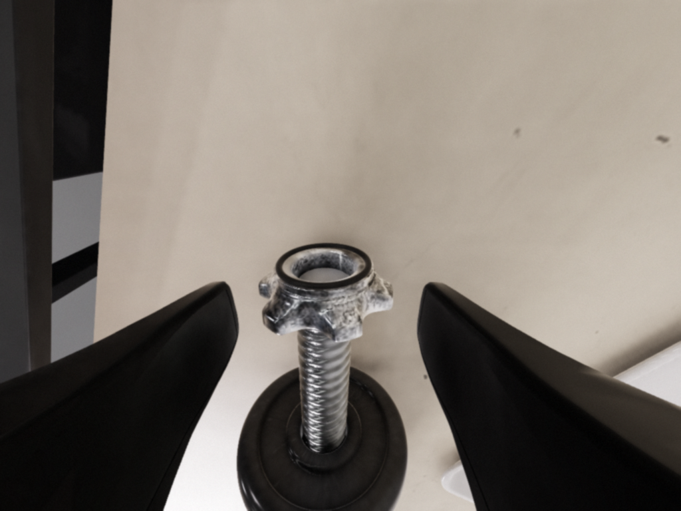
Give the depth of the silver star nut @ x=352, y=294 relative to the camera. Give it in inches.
3.4 inches
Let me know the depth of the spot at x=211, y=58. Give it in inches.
4.2 inches
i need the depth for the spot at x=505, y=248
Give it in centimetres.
14.7 centimetres
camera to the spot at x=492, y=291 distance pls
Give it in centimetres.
16.0 centimetres
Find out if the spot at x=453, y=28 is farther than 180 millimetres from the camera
nope
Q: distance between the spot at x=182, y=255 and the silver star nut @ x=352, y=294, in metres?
0.115 metres
